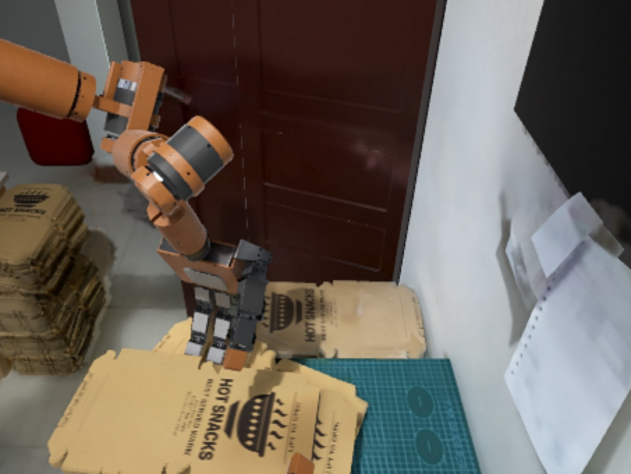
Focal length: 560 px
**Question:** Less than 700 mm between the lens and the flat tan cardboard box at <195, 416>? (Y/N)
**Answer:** N

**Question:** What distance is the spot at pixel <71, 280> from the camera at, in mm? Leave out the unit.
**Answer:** 1868

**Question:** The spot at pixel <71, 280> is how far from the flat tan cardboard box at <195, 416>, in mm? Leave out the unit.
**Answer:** 1230

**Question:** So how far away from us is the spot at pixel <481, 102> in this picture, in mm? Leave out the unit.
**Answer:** 857

